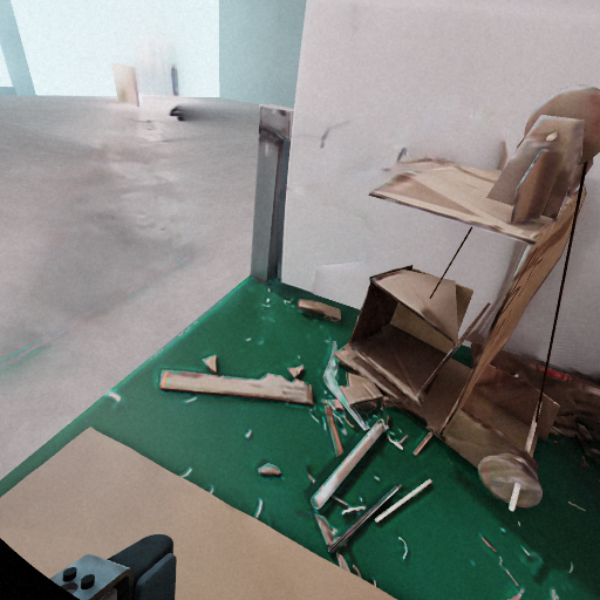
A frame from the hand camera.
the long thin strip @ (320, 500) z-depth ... 30.7 centimetres
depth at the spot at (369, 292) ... 41.7 centimetres
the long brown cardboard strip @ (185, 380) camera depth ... 41.2 centimetres
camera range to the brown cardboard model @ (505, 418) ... 42.2 centimetres
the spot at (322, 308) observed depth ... 57.8 centimetres
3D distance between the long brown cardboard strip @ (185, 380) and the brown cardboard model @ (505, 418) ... 40.0 centimetres
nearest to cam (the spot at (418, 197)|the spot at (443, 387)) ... The spot at (418, 197)
